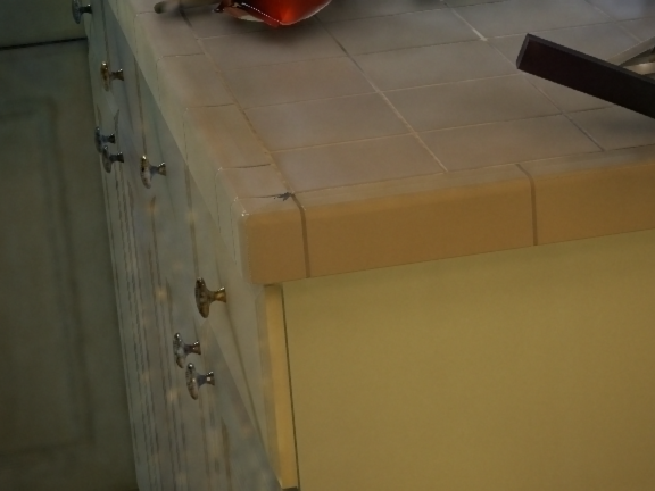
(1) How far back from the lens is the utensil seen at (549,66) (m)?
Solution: 1.59
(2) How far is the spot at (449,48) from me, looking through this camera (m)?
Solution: 1.85
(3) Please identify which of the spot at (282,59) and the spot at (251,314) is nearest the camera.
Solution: spot at (251,314)
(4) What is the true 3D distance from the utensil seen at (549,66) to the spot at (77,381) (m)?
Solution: 1.47
